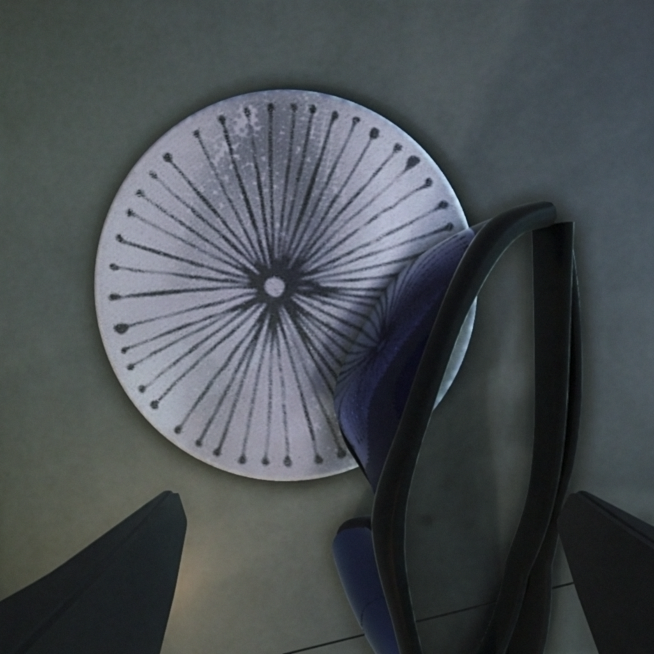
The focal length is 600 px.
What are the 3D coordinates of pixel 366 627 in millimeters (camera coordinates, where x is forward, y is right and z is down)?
(140, 9, 70)

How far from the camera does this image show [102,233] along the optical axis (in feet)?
0.545

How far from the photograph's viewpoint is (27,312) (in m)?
0.178

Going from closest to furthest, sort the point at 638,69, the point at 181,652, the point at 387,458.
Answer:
the point at 387,458 → the point at 638,69 → the point at 181,652

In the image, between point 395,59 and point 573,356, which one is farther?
point 395,59

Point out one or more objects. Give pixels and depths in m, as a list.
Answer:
- white round disc (230, 293): 0.162 m
- sunglasses (370, 422): 0.131 m

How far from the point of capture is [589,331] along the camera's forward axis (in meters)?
0.157

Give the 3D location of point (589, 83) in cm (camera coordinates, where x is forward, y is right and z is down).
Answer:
(15.6, 6.8, -6.3)

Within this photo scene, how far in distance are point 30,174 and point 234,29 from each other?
0.238 feet

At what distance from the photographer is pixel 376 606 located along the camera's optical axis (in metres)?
0.132

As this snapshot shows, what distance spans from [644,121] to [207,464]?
5.84 inches

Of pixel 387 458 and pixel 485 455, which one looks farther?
pixel 485 455

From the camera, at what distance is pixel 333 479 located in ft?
0.549

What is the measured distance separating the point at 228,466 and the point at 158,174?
0.081 m

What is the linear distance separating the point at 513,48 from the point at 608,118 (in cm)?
3.1

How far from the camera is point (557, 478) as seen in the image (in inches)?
5.52

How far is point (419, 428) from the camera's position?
0.386 feet

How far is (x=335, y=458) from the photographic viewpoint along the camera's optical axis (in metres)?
0.159
